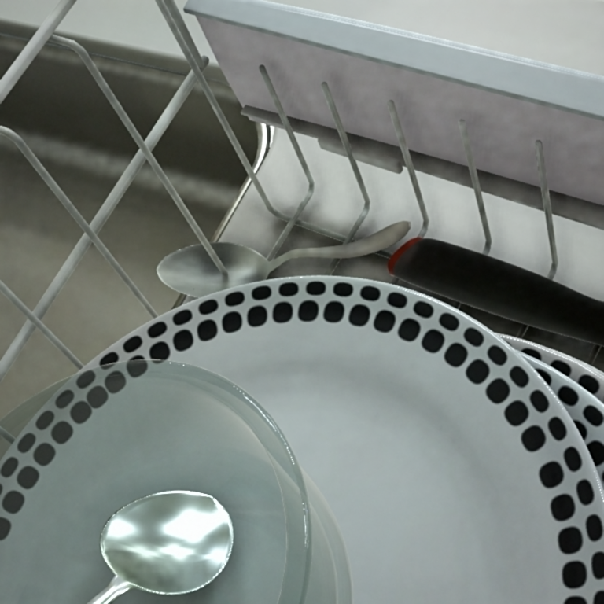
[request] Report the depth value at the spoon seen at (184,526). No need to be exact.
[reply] Close to 17 in.
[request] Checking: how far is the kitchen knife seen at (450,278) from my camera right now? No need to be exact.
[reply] Its depth is about 21 in.
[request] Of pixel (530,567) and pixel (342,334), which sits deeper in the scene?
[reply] Pixel (342,334), it's more distant.
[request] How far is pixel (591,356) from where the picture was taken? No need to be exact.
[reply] Estimated at 20 in.
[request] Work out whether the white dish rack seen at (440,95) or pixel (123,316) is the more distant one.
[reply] It would be pixel (123,316).
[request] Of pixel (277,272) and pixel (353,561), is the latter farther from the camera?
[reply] no
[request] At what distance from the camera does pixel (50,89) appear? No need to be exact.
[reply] It's roughly 31 in from the lens.
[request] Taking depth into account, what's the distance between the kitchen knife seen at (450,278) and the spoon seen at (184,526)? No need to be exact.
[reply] I'd say 7 in.
